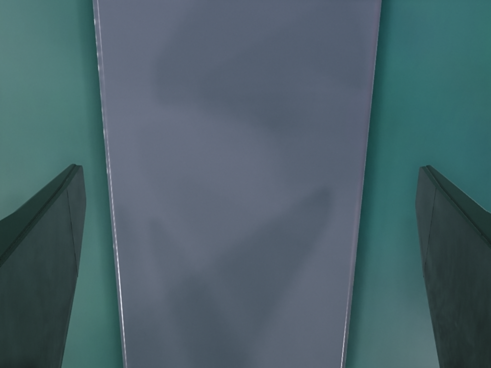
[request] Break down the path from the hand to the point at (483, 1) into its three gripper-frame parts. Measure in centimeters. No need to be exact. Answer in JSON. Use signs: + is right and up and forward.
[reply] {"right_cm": 7, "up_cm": 5, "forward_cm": 3}
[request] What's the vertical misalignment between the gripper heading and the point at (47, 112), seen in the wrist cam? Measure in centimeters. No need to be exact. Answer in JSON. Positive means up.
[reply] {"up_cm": 2}
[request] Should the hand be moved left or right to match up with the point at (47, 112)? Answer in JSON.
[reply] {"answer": "left"}
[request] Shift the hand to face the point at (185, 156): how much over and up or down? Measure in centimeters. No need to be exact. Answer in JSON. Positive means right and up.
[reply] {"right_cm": -2, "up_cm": 1}
